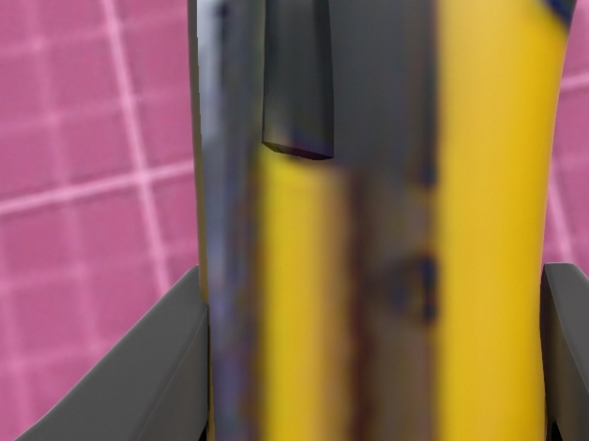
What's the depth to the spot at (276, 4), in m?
~0.105 m

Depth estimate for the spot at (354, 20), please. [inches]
~4.2 in

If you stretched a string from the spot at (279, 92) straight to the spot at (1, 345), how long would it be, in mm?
~74 mm

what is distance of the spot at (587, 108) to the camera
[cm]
~15.8 cm

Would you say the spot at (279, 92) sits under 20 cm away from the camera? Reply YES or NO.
YES

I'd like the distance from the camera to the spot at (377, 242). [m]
~0.104 m

